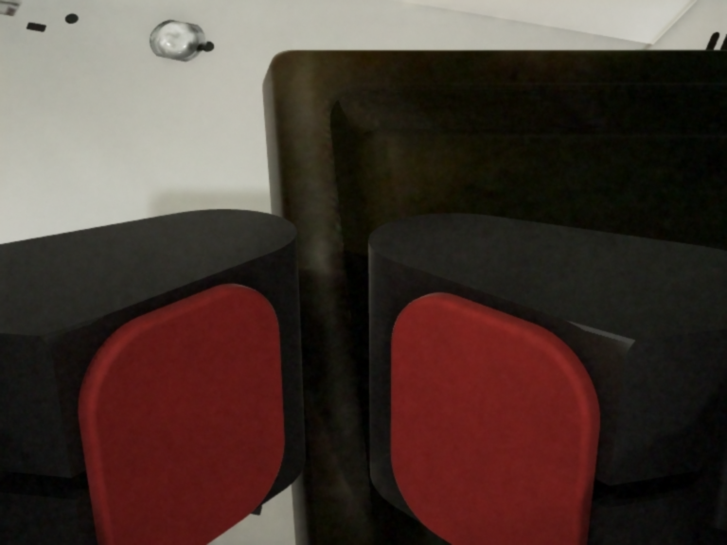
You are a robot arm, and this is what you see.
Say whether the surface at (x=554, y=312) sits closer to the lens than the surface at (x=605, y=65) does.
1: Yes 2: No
1
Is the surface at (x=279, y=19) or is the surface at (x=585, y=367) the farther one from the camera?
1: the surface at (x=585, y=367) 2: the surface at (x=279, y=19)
2
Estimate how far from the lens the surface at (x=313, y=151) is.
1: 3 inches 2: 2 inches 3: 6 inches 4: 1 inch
3
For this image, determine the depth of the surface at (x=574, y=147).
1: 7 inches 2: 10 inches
1
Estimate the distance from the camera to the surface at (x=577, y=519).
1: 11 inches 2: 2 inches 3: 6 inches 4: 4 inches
4
